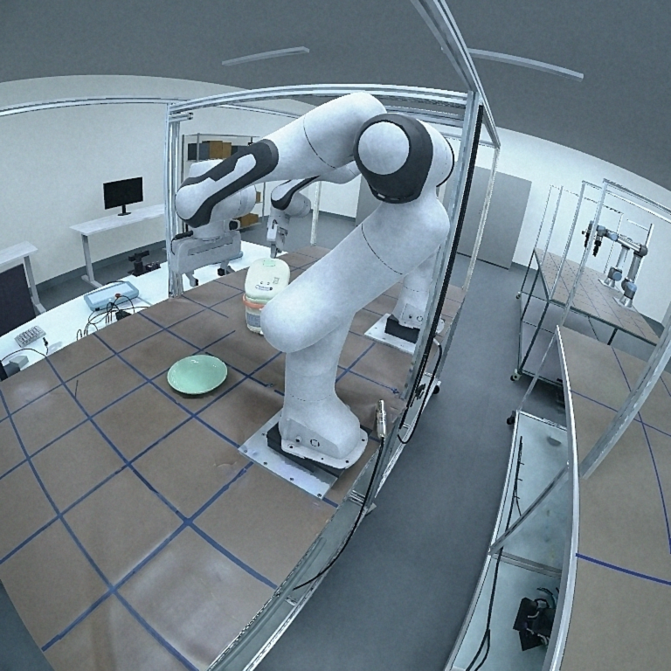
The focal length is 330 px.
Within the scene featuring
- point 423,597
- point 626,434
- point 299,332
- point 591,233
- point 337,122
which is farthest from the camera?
point 591,233

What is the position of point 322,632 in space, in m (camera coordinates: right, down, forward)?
(-0.051, 1.196, 0.971)

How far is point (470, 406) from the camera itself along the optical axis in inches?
90.88

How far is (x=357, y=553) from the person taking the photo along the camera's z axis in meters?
1.32

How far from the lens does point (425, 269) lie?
1.23 meters

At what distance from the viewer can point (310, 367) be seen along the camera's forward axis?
0.65m

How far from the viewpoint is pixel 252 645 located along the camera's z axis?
811mm

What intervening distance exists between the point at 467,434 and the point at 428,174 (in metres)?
2.04

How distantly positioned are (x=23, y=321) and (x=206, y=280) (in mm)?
1112

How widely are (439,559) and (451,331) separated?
142.5cm

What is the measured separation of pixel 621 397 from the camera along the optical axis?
1.15m

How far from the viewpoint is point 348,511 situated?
1.40 meters

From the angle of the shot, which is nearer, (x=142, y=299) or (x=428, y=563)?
(x=428, y=563)

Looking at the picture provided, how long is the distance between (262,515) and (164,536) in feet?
0.74

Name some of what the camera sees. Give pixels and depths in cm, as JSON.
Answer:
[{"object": "green plate", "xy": [205, 379], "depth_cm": 101.0}]

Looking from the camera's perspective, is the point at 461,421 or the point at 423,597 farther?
the point at 461,421

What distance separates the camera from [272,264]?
4.079 ft

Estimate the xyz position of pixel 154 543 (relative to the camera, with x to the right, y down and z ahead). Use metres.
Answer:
(-0.383, 0.440, 0.536)
